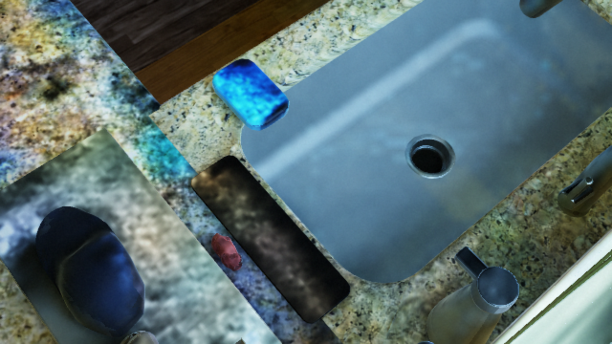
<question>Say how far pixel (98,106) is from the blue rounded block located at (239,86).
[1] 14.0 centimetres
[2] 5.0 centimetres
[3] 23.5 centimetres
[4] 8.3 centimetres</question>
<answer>[3] 23.5 centimetres</answer>
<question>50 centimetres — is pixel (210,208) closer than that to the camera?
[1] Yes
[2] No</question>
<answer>[2] No</answer>
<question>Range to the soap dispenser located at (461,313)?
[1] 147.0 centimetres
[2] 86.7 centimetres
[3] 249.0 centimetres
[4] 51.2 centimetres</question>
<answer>[2] 86.7 centimetres</answer>
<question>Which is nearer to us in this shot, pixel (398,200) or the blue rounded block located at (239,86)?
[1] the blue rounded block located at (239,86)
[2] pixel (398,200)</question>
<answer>[1] the blue rounded block located at (239,86)</answer>
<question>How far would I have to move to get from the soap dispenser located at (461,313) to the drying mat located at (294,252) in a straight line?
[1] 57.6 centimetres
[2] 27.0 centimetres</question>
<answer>[2] 27.0 centimetres</answer>
